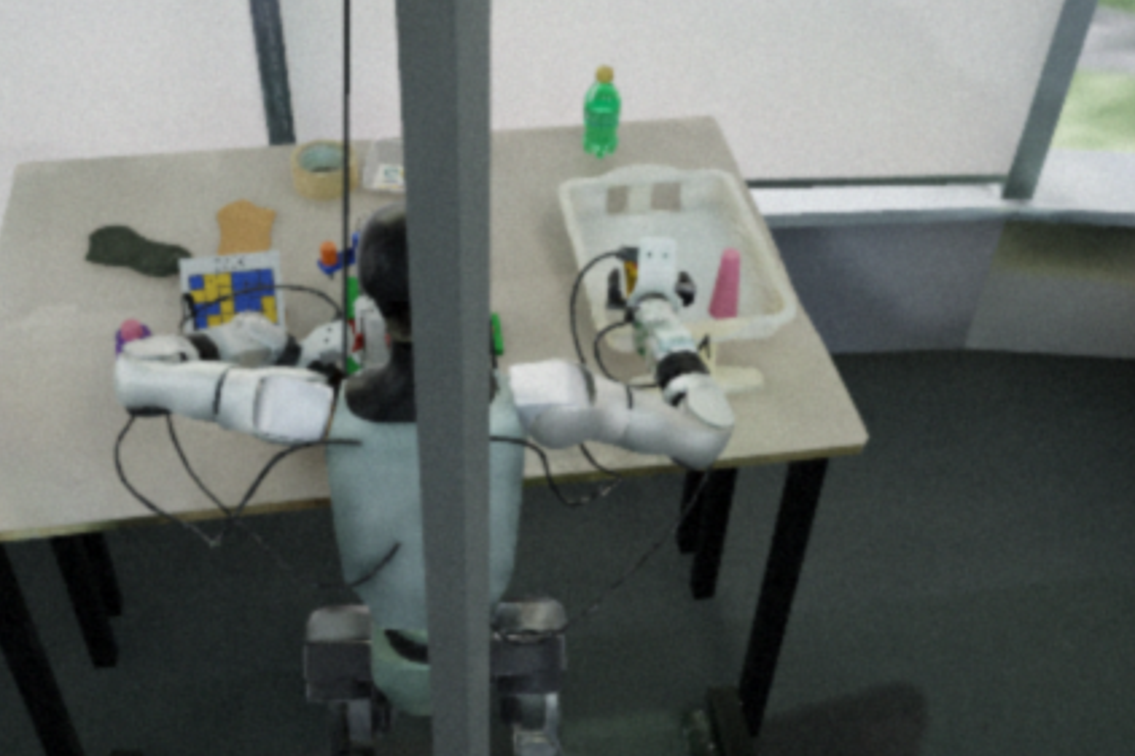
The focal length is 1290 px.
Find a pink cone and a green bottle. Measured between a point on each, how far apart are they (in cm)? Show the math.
Pink cone: at (730, 294), depth ≈ 177.1 cm
Green bottle: at (595, 114), depth ≈ 211.8 cm
Difference in the image plane ≈ 34.2 cm
Depth difference = 211.8 - 177.1 = 34.7 cm
Total distance = sqrt(difference in the image plane^2 + depth difference^2) = sqrt(34.2^2 + 34.7^2) = 48.7 cm
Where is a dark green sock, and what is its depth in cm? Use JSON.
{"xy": [160, 259], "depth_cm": 194.5}
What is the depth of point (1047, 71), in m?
2.487
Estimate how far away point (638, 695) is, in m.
2.283
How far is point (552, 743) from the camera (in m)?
1.894
